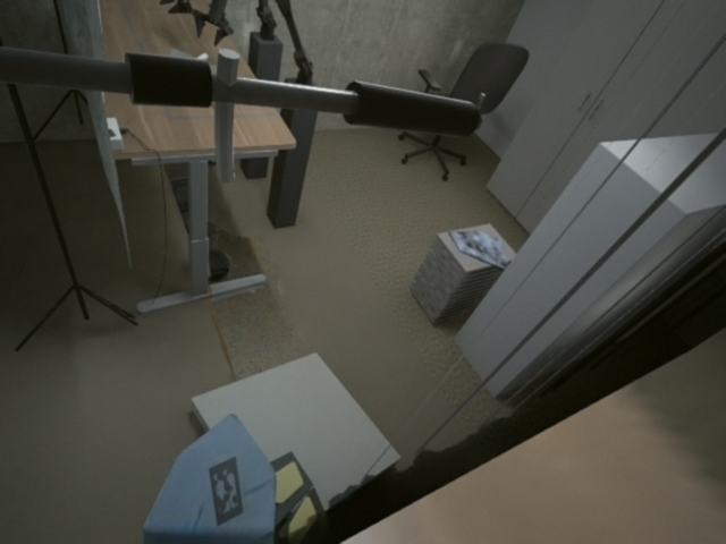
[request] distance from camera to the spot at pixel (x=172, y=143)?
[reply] 5.4 ft
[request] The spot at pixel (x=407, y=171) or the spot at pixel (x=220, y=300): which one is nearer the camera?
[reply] The spot at pixel (x=220, y=300)
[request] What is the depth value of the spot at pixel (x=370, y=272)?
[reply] 9.1 ft
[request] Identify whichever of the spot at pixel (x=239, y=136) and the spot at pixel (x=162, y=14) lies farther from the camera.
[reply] The spot at pixel (x=162, y=14)
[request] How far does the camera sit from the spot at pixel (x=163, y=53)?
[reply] 6.8 ft
